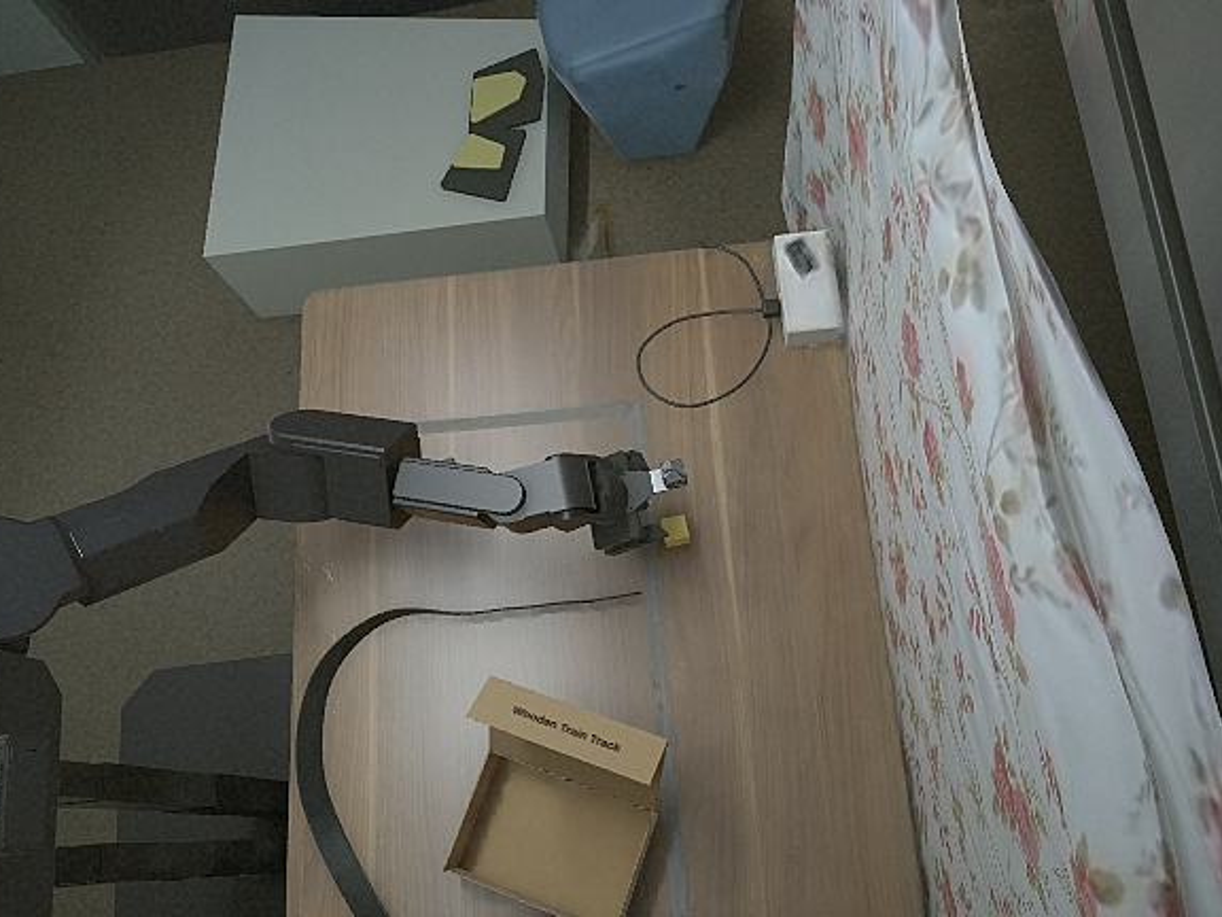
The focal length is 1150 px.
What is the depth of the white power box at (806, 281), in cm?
150.2
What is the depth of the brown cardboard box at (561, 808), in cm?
133.3
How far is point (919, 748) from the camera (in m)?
1.237
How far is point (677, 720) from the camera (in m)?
1.357
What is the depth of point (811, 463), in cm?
143.1
